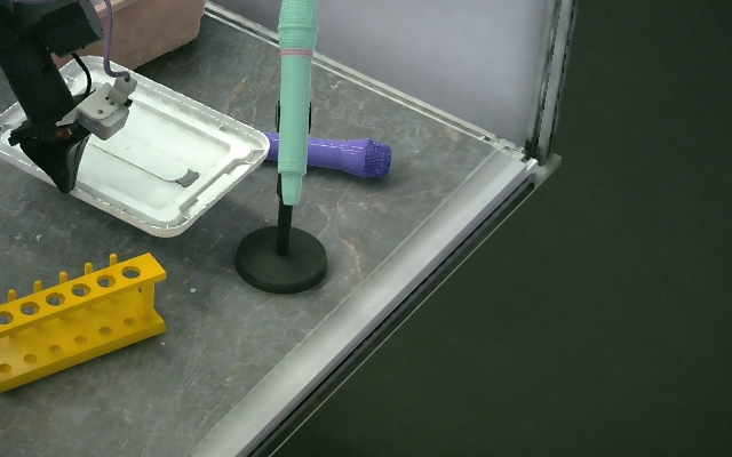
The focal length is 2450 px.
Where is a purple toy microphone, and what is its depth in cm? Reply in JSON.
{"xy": [325, 152], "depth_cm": 303.9}
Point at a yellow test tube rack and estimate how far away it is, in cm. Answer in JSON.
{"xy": [39, 357], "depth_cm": 275.1}
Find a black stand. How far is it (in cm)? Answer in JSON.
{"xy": [273, 271], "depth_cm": 288.9}
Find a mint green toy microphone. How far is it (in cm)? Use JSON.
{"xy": [292, 110], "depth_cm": 273.8}
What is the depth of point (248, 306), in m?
2.865
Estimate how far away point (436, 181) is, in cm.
307.1
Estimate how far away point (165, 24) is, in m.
3.165
